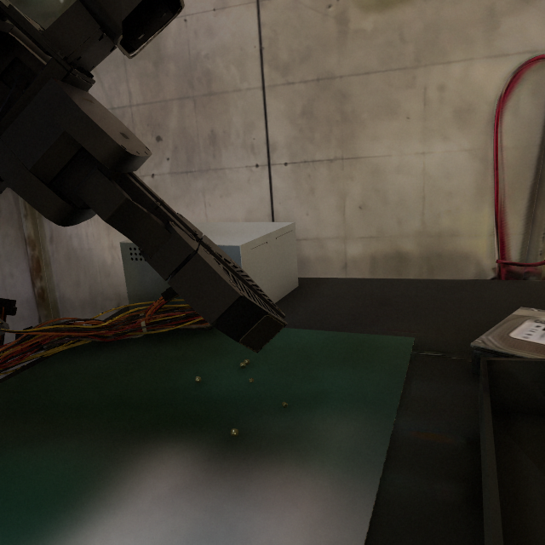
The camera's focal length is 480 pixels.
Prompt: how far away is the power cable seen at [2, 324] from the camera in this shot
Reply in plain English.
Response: Estimated at 385 mm.

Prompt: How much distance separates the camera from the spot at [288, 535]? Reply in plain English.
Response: The camera is 207 mm from the spot at [288, 535].

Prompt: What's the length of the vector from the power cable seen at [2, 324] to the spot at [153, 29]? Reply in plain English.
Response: roughly 256 mm

